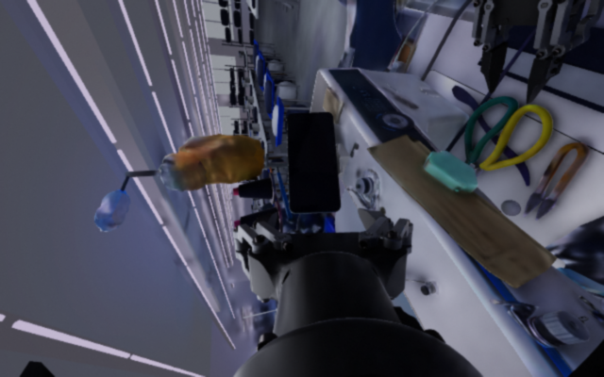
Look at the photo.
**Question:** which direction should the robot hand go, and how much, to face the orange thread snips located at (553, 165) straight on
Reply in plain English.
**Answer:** Translate 11 inches right and 2 inches up.

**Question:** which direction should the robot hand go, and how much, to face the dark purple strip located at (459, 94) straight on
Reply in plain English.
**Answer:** Translate 10 inches right and 6 inches up.

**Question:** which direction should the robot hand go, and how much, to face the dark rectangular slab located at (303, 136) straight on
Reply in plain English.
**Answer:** Translate 1 inch left and 3 inches up.

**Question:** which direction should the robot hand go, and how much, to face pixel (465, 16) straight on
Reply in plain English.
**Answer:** Translate 10 inches right and 11 inches up.

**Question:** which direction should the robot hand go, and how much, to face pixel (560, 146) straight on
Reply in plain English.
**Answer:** Translate 12 inches right and 3 inches up.

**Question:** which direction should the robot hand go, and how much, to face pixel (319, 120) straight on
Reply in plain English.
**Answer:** Translate 0 inches right and 4 inches up.

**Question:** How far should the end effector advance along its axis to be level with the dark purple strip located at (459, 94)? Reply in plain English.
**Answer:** That'd be 7 inches.

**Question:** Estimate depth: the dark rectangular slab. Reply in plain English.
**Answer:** That's 13 inches.

